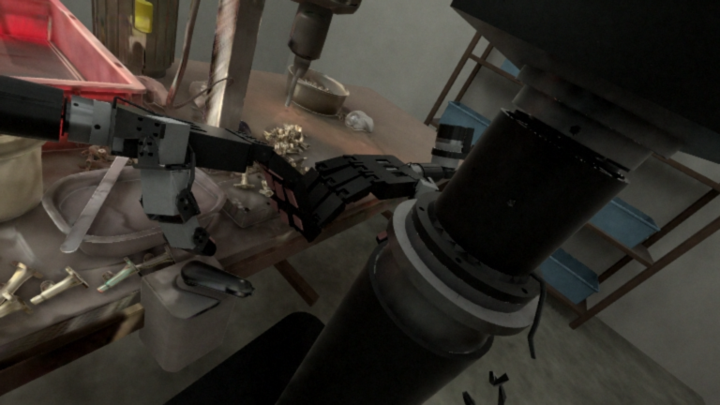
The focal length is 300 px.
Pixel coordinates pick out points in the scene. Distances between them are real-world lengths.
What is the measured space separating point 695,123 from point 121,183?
57.7cm

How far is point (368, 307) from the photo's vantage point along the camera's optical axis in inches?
12.60

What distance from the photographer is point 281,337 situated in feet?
2.701

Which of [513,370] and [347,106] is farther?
[513,370]

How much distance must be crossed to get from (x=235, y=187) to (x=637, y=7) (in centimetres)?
54.3

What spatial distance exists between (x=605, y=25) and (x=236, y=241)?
494 mm

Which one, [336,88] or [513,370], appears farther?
[513,370]

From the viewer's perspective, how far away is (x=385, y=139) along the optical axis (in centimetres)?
120.9

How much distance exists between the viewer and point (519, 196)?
0.748ft

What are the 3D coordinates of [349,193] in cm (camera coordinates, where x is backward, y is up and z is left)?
(-49.6, 1.5, 1.8)

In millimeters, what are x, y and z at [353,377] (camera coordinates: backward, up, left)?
(-348, -205, 7)

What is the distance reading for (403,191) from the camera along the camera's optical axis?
58.5 centimetres

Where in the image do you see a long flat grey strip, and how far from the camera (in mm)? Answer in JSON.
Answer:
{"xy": [86, 218], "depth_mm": 351}

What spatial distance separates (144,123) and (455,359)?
360mm

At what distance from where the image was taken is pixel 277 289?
1.405 m

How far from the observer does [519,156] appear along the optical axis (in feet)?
0.736

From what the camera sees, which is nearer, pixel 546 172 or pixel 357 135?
pixel 546 172

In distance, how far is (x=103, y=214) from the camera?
382 mm

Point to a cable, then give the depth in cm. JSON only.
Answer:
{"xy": [172, 93], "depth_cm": 45.8}
